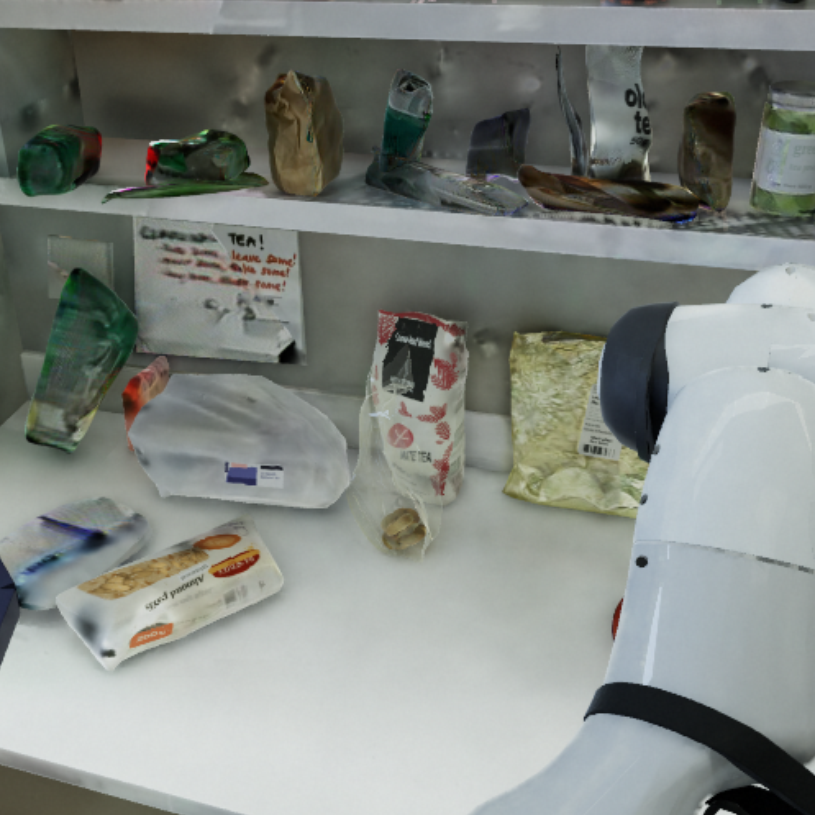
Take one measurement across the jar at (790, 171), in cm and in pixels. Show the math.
Actual size: about 12.0 cm
Edge pixels: (783, 217), (800, 111)
Apparent size = sqrt((800 - 783)^2 + (217 - 111)^2) = 107 px
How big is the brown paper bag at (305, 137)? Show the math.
Actual size: about 15.1 cm
Edge pixels: (300, 72), (311, 196)
Apparent size = sqrt((311 - 300)^2 + (196 - 72)^2) = 124 px
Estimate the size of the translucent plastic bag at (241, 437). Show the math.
Actual size: about 32.3 cm
Edge pixels: (129, 429), (345, 446)
Apparent size = sqrt((345 - 129)^2 + (446 - 429)^2) = 217 px
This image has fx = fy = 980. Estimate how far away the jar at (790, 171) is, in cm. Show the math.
Distance = focal length * actual size / apparent size = 980 * 12.0 / 107 = 109.9 cm
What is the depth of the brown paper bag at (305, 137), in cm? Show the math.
Distance = focal length * actual size / apparent size = 980 * 15.1 / 124 = 119.3 cm
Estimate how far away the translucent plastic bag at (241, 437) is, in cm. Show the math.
Distance = focal length * actual size / apparent size = 980 * 32.3 / 217 = 145.9 cm
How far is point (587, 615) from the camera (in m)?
1.234
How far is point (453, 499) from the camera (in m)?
1.449
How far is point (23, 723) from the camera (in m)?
1.113
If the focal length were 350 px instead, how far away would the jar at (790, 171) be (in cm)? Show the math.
Distance = focal length * actual size / apparent size = 350 * 12.0 / 107 = 39.3 cm
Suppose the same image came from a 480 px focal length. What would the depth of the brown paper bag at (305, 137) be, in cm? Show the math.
Distance = focal length * actual size / apparent size = 480 * 15.1 / 124 = 58.5 cm
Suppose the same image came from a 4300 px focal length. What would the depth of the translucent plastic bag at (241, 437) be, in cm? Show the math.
Distance = focal length * actual size / apparent size = 4300 * 32.3 / 217 = 640.0 cm
